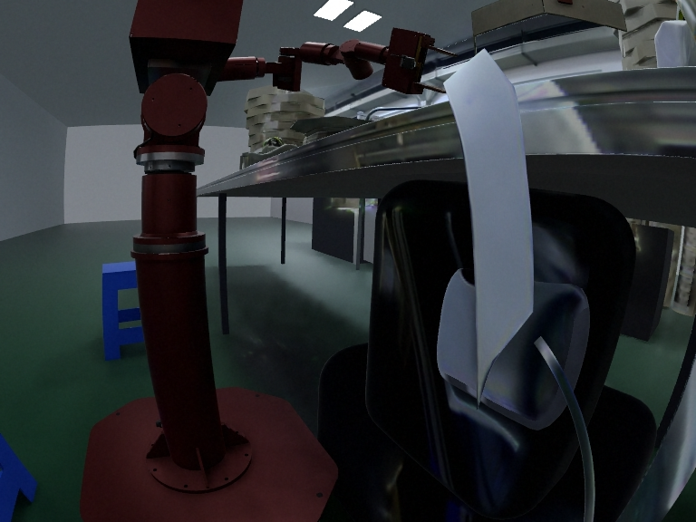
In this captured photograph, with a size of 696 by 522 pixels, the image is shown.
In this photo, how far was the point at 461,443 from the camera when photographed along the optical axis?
0.33m

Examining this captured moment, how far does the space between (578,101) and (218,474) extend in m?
0.80

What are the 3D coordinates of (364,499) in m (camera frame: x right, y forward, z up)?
(0.035, 0.581, -0.497)

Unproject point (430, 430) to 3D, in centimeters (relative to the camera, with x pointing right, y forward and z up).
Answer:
(10.4, 38.2, -21.4)

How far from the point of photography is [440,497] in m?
0.40

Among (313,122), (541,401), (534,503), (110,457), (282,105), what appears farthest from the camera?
(282,105)

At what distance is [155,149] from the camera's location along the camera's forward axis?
0.45m

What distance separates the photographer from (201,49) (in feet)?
1.35

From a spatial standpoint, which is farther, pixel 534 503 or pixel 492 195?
pixel 534 503

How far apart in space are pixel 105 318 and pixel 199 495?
126.5 centimetres

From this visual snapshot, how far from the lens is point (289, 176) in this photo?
2.251 feet

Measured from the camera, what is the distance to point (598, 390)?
0.28 m

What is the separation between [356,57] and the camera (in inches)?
28.37

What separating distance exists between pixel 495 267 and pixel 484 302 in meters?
0.03

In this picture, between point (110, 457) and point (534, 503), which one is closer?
point (534, 503)

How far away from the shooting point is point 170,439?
0.55 m

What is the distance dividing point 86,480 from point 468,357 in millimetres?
769

